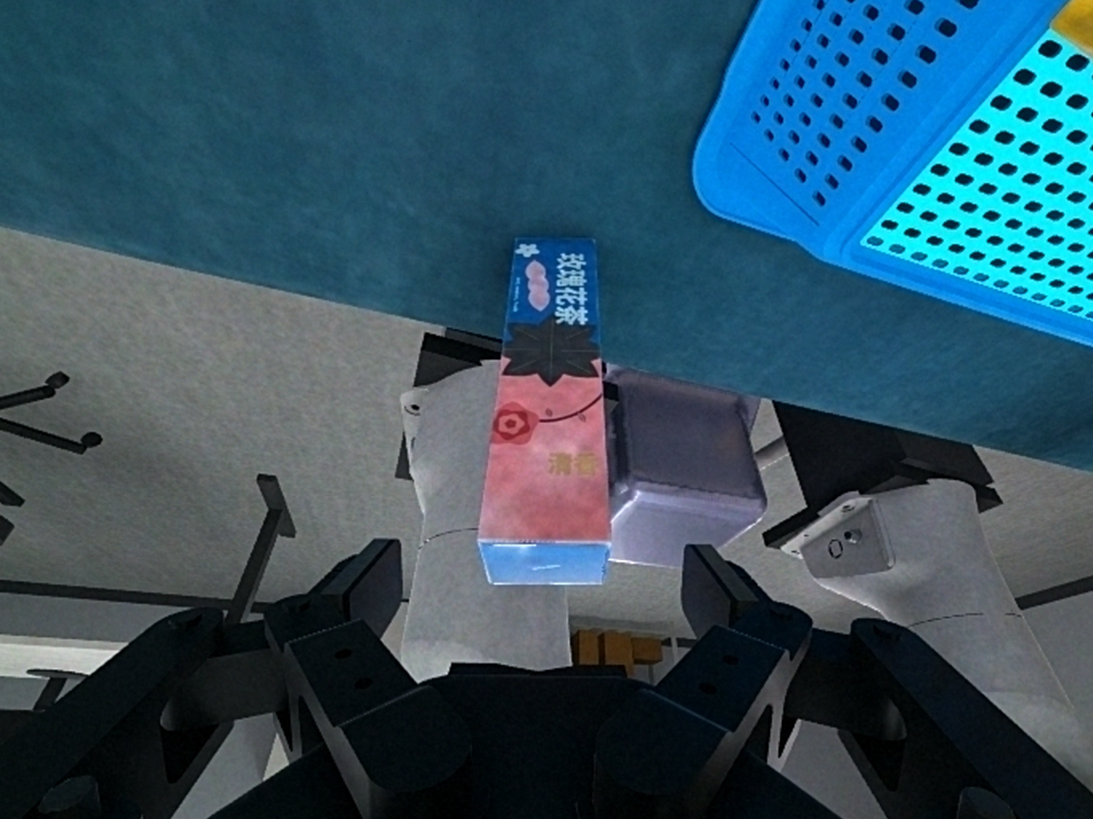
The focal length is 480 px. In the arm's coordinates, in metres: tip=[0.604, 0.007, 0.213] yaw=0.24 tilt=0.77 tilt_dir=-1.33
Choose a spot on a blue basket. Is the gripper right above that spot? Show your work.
Blue basket: pixel (997, 47)
Going straight down, the gripper lands at: (551, 190)
Error right in the picture: about 0.138 m
Error up in the picture: about 0.098 m
Picture right, in the arm's axes = (cos(yaw), sin(yaw)) = (cos(0.24), sin(0.24)) = (0.971, 0.238)
Picture up, in the arm's axes = (-sin(yaw), cos(yaw)) = (-0.238, 0.971)
Move = error right * picture right + error up * picture up = 0.138 * (0.971, 0.238) + 0.098 * (-0.238, 0.971) = (0.111, 0.128) m
New position = tip + move = (0.604, 0.007) + (0.111, 0.128) = (0.715, 0.135) m
Length of the move = sqrt(0.111^2 + 0.128^2) = 0.169 m
Lined up (within 0.02 m)? 0.169 >= 0.02, so no
